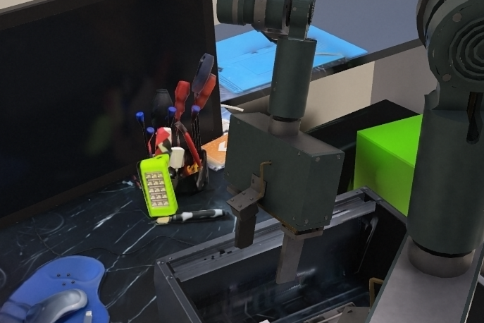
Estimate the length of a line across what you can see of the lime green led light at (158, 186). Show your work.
True size: about 6.4 cm
Opposite edges: (143, 191), (171, 183)
Apparent size = sqrt((171 - 143)^2 + (191 - 183)^2) = 29 px
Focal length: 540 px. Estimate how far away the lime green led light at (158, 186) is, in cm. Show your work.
Distance from the camera = focal length * true size / apparent size = 540 * 6.4 / 29 = 119.2 cm
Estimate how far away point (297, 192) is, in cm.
55.0
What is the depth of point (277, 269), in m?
0.616
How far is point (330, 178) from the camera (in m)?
0.548
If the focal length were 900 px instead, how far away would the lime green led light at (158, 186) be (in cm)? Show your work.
Distance from the camera = focal length * true size / apparent size = 900 * 6.4 / 29 = 198.6 cm
